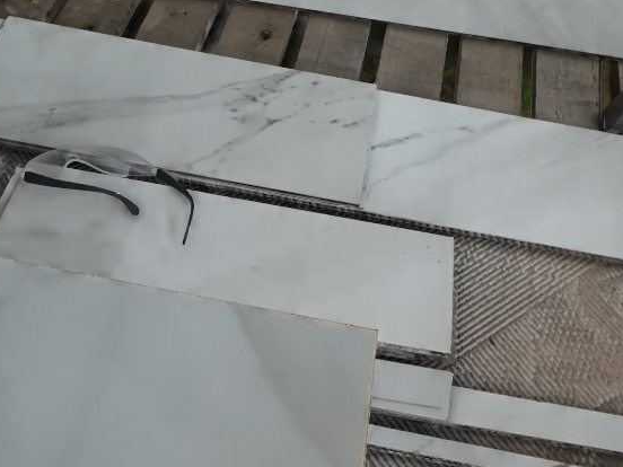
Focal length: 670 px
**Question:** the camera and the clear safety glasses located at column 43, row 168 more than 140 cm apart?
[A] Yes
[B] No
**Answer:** B

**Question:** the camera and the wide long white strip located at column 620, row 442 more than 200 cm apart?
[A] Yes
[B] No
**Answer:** B

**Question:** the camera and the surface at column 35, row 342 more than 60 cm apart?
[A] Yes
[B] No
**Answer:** B

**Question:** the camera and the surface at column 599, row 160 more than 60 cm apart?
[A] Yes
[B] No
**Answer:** A

